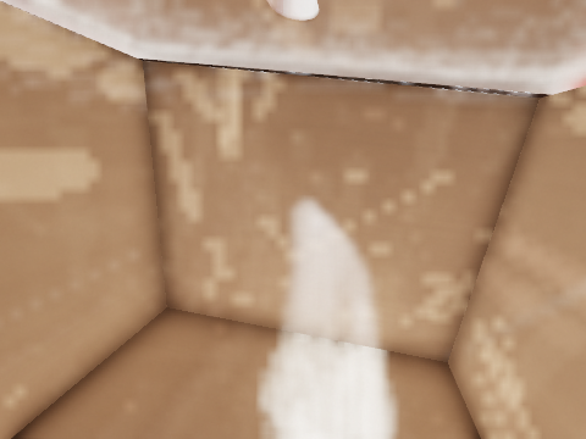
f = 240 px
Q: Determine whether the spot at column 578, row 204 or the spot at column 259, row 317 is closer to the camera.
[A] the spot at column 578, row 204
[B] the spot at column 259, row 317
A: A
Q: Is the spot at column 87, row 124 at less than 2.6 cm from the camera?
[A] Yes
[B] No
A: B
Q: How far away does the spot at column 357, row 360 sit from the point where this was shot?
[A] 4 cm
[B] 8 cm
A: B
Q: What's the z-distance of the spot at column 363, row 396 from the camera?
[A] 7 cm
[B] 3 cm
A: A
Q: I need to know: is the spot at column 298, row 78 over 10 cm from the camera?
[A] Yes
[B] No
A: B
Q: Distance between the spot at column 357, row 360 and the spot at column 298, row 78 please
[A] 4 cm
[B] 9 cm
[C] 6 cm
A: B
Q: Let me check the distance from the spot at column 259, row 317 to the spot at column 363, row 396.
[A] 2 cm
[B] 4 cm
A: B
